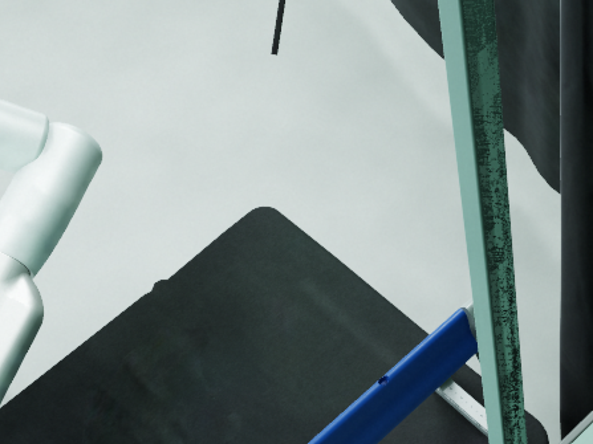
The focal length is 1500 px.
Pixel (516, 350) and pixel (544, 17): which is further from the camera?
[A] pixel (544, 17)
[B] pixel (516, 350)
[A] pixel (544, 17)
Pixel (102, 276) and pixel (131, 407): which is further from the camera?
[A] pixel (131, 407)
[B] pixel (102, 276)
[B] pixel (102, 276)
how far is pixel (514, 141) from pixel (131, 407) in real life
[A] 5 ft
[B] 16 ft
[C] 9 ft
[A] 5 ft
